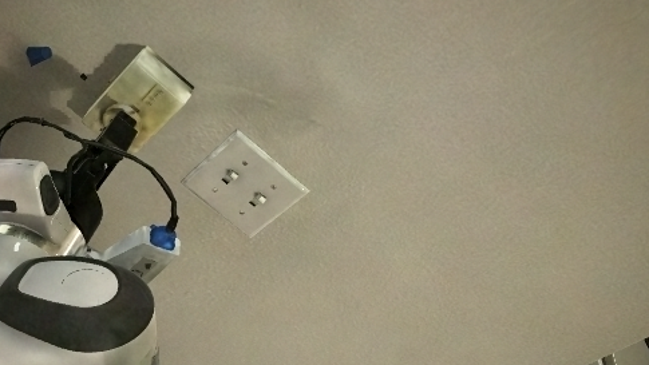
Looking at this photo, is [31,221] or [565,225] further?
[565,225]

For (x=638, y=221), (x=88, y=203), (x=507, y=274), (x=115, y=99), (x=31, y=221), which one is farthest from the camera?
(x=507, y=274)

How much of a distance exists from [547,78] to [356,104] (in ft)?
0.66

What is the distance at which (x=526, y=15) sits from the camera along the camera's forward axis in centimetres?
71.0

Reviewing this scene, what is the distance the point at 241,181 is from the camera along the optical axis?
86.3 centimetres

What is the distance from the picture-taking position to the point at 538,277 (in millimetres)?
897

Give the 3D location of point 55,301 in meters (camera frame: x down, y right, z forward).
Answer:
(0.083, -0.188, 0.486)

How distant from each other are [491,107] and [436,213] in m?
0.15

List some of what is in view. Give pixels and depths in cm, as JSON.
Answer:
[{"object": "thermostat", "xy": [154, 104], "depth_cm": 77.2}, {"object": "light switch plate", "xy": [260, 173], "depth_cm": 85.2}]

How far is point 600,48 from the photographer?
0.72 meters

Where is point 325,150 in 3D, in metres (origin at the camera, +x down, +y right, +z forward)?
(-0.037, 0.001, 0.828)

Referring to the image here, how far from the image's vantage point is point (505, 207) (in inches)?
33.21

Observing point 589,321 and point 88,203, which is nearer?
point 88,203

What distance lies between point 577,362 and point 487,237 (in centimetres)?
25.0

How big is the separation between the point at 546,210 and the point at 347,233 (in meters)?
0.24

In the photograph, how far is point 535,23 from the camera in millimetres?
714

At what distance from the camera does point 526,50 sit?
73.1 cm

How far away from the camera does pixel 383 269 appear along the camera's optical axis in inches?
36.27
